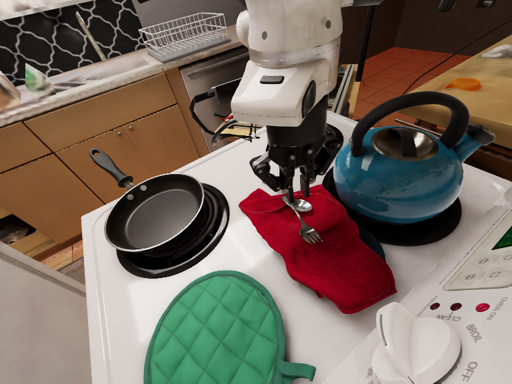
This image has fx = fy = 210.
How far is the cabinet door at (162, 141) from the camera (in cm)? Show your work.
True span: about 38.5 cm
Opposite edges: (138, 152), (189, 131)
Span in the image = sqrt((189 - 138)^2 + (152 - 131)^2) = 55 px
Distance from the camera = focal length * true span / span in the image = 210 * 38.5 / 55 = 147.0 cm
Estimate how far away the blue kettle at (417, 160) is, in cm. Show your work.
True span: about 18.5 cm
Opposite edges: (358, 122), (461, 189)
Span in the image = sqrt((461 - 358)^2 + (189 - 122)^2) = 123 px
Distance from the camera = focal length * true span / span in the image = 210 * 18.5 / 123 = 31.6 cm
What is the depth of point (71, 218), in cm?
148.9
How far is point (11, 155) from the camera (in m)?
1.15
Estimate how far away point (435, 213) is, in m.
0.34
